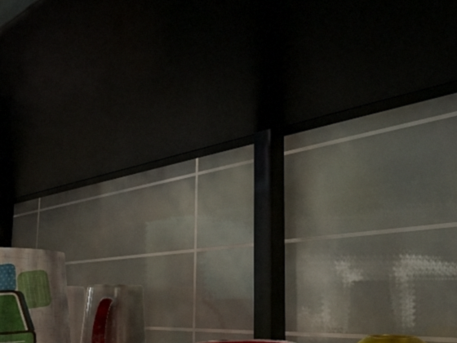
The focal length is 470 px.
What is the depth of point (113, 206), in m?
0.735
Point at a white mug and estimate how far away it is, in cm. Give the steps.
Position in the image: (105, 307)
Endpoints: (81, 329), (145, 329)
Size in pixels = 145 − 81 = 64 px
Physical size ≈ 7.8 cm
Depth = focal length × physical size ÷ size in pixels = 470 × 7.8 ÷ 64 = 57.3 cm
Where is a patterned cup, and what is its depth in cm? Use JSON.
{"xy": [18, 337], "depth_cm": 27.9}
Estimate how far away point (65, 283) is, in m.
0.319
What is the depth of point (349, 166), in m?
0.495
